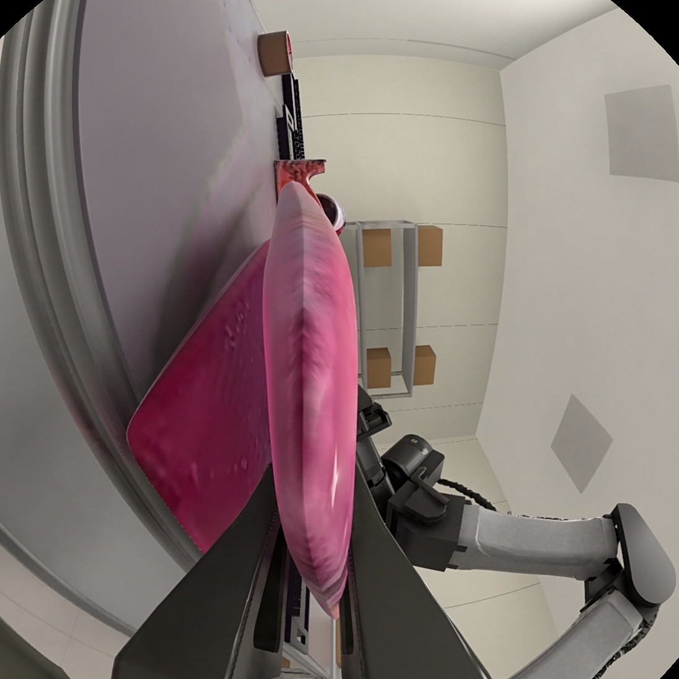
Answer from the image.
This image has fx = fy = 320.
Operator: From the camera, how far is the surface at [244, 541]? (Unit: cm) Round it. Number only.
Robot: 5
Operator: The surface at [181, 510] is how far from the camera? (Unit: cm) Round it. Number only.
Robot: 13
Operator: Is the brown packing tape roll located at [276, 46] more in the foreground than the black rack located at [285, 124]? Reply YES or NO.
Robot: YES
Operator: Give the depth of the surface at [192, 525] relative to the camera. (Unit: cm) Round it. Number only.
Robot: 14
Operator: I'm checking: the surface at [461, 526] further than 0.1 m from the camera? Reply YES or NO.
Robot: YES
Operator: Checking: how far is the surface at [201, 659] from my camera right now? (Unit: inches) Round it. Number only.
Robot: 1
